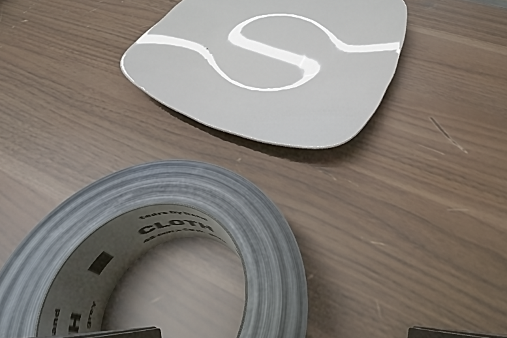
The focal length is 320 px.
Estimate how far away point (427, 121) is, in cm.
25.0
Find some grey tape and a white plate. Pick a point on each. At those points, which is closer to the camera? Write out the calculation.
Grey tape: at (70, 263), depth ~ 14.5 cm
White plate: at (262, 27), depth ~ 30.9 cm
Comparison: 14.5 < 30.9
Answer: grey tape
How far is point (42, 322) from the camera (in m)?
0.130
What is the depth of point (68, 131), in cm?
24.6
